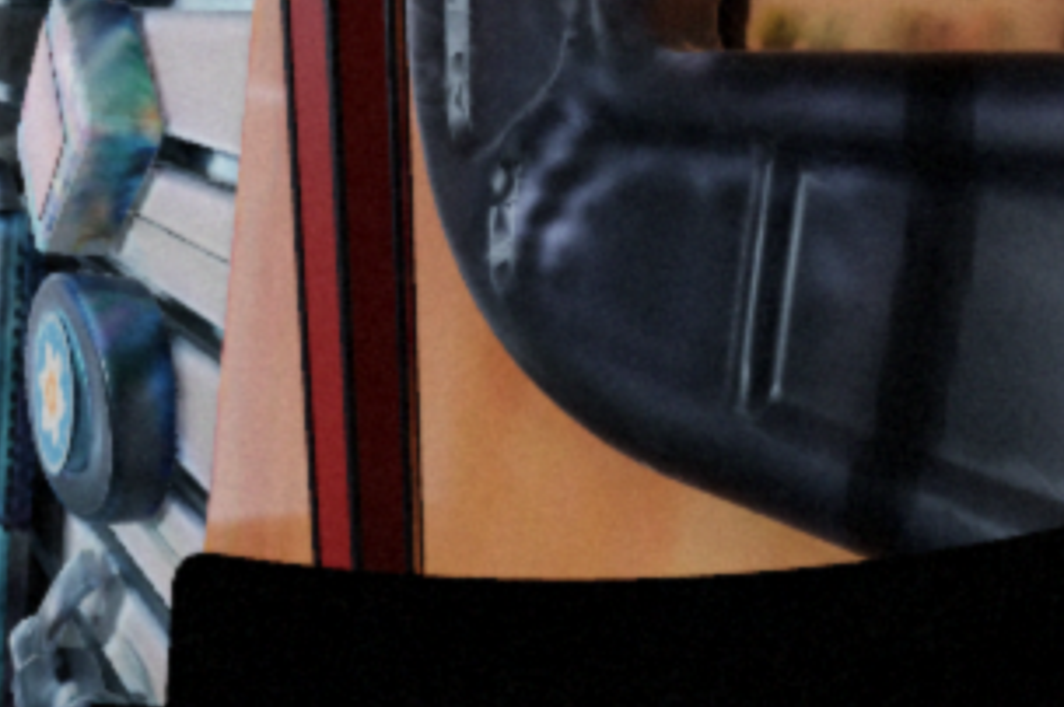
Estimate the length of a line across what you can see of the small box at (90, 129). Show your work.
Actual size ≈ 8.0 cm
Endpoints: (66, 253), (117, 0)
Apparent size = √((117 - 66)² + (253 - 0)²) = 258 px
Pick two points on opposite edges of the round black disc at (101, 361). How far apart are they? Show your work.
Actual size ≈ 7.3 cm
Endpoints: (101, 273), (101, 525)
Apparent size = 525 - 273 = 252 px
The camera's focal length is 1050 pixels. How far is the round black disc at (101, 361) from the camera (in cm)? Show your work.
Depth = focal length × actual size / apparent size = 1050 × 7.3 / 252 = 30.4 cm
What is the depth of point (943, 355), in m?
0.088
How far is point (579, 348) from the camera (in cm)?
12.3
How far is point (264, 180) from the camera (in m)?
0.239
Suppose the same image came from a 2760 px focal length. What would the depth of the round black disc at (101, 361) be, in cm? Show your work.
Depth = focal length × actual size / apparent size = 2760 × 7.3 / 252 = 80.0 cm
